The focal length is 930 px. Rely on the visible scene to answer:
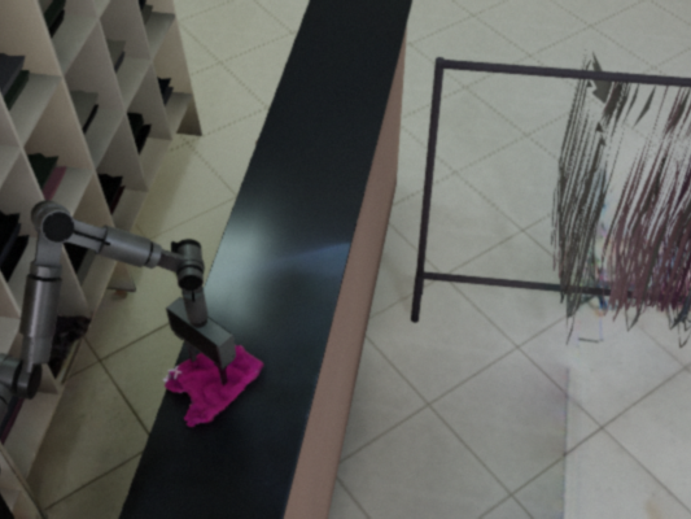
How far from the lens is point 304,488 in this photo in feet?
7.403

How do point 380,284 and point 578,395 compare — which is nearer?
point 578,395

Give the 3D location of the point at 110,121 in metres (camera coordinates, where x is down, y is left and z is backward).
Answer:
(-0.491, 0.835, -3.298)

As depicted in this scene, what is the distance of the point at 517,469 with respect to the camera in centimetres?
310.8

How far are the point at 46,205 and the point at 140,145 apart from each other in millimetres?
1978

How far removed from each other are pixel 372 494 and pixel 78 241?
1.639 meters

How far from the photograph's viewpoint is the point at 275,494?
1.930 meters

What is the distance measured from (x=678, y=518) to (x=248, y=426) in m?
1.680

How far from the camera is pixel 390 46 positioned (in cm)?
296.5

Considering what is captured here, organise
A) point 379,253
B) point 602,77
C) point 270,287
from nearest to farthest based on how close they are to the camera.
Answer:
point 270,287 < point 602,77 < point 379,253

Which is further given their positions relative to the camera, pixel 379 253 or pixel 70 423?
pixel 379 253

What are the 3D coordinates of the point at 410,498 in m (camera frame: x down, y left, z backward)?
(0.784, -0.213, -3.035)

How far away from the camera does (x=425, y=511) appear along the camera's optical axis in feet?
9.861

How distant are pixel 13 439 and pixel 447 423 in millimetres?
1432

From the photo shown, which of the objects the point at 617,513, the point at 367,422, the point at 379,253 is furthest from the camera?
the point at 379,253

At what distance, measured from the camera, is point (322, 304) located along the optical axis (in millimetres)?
2266

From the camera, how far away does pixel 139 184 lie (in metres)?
3.610

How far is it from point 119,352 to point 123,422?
0.302 meters

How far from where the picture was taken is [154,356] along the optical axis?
134.23 inches

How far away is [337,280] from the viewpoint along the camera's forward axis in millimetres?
2316

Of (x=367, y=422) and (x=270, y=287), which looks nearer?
(x=270, y=287)

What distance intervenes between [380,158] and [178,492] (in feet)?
4.854

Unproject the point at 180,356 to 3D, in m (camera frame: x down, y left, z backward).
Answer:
(0.225, 0.384, -2.163)
